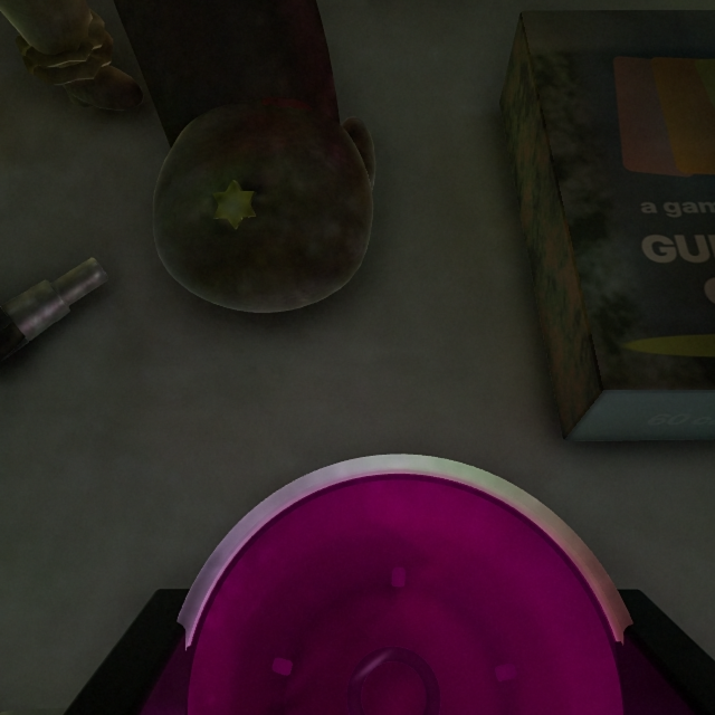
the spot at 121,477 camera depth = 0.146 meters
the pen at pixel 15,326 camera range = 0.151 meters
estimated 3D distance, the pen at pixel 15,326 to the brown toy at pixel 239,165 = 0.064 meters
d(the spot at 28,627, the standing figurine at pixel 50,28) = 0.133 meters
